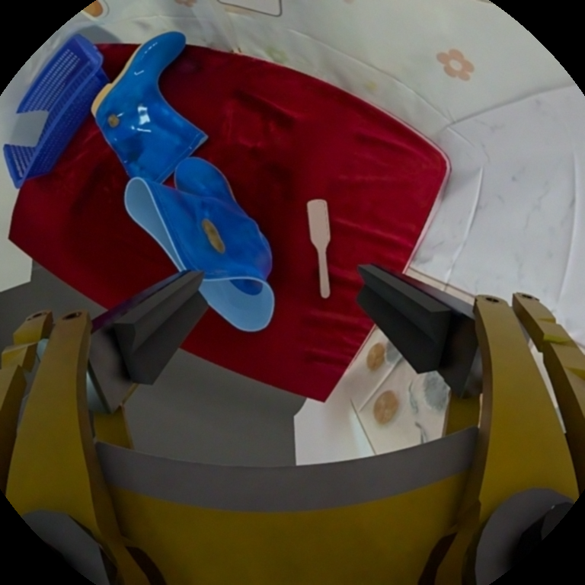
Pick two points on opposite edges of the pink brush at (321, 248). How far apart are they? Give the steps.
Actual size ~ 17.2 cm
Endpoints: (316, 199), (326, 297)
Size in pixels = sqrt((326 - 316)**2 + (297 - 199)**2) = 99 px
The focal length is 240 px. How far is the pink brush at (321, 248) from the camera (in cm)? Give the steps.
Distance from the camera = focal length * actual size / size in pixels = 240 * 17.2 / 99 = 41.7 cm
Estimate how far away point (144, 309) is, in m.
0.064
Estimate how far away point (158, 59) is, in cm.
25.8
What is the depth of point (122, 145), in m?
0.321
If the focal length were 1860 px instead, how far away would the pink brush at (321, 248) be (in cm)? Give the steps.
Distance from the camera = focal length * actual size / size in pixels = 1860 * 17.2 / 99 = 323.2 cm
